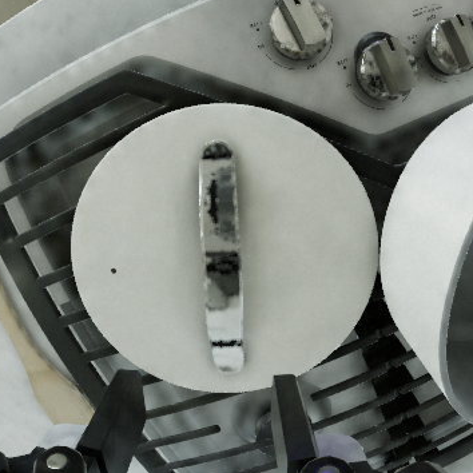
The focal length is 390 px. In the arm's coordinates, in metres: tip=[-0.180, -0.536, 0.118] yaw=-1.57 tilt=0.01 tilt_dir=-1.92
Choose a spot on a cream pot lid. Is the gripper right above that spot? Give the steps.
Cream pot lid: at (191, 227)
Where the gripper would land: (218, 276)
Offset right in the picture ≈ -0.017 m
Offset up in the picture ≈ 0.019 m
Picture right, in the arm's axes = (cos(yaw), sin(yaw)) = (cos(-1.57), sin(-1.57)) = (0.001, -1.000)
Picture up, in the arm's axes = (-sin(yaw), cos(yaw)) = (1.000, 0.001)
Move = offset right × picture right + offset up × picture up = -0.017 × (0.001, -1.000) + 0.019 × (1.000, 0.001) = (0.019, 0.017) m
New position = tip + move = (-0.180, -0.536) + (0.019, 0.017) = (-0.161, -0.519) m
Length of the move = √(0.019² + 0.017²) = 0.025 m
Lined up (within 0.02 m)? 0.025 ≥ 0.02, so no
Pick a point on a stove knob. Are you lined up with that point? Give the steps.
Stove knob: at (458, 51)
Where the gripper would land: (218, 276)
Offset right in the picture ≈ 0.167 m
Offset up in the picture ≈ 0.137 m
Picture right, in the arm's axes = (cos(yaw), sin(yaw)) = (cos(-1.57), sin(-1.57)) = (0.001, -1.000)
Picture up, in the arm's axes = (-sin(yaw), cos(yaw)) = (1.000, 0.001)
Move = offset right × picture right + offset up × picture up = 0.167 × (0.001, -1.000) + 0.137 × (1.000, 0.001) = (0.137, -0.167) m
New position = tip + move = (-0.180, -0.536) + (0.137, -0.167) = (-0.043, -0.703) m
Length of the move = √(0.137² + (-0.167)²) = 0.216 m
Lined up (within 0.02 m)? 0.216 ≥ 0.02, so no
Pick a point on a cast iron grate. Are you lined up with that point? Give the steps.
Cast iron grate: at (11, 242)
Where the gripper would land: (218, 276)
Offset right in the picture ≈ -0.157 m
Offset up in the picture ≈ 0.000 m
Picture right, in the arm's axes = (cos(yaw), sin(yaw)) = (cos(-1.57), sin(-1.57)) = (0.001, -1.000)
Picture up, in the arm's axes = (-sin(yaw), cos(yaw)) = (1.000, 0.001)
Move = offset right × picture right + offset up × picture up = -0.157 × (0.001, -1.000) + 0.000 × (1.000, 0.001) = (0.000, 0.157) m
New position = tip + move = (-0.180, -0.536) + (0.000, 0.157) = (-0.180, -0.379) m
Length of the move = √(0.000² + 0.157²) = 0.157 m
Lined up (within 0.02 m)? 0.157 ≥ 0.02, so no
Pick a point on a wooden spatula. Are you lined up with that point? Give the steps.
Wooden spatula: at (67, 410)
Where the gripper would land: (218, 276)
Offset right in the picture ≈ -0.166 m
Offset up in the picture ≈ -0.200 m
Picture right, in the arm's axes = (cos(yaw), sin(yaw)) = (cos(-1.57), sin(-1.57)) = (0.001, -1.000)
Picture up, in the arm's axes = (-sin(yaw), cos(yaw)) = (1.000, 0.001)
Move = offset right × picture right + offset up × picture up = -0.166 × (0.001, -1.000) + (-0.200) × (1.000, 0.001) = (-0.200, 0.166) m
New position = tip + move = (-0.180, -0.536) + (-0.200, 0.166) = (-0.380, -0.370) m
Length of the move = √((-0.200)² + 0.166²) = 0.260 m
Lined up (within 0.02 m)? 0.260 ≥ 0.02, so no
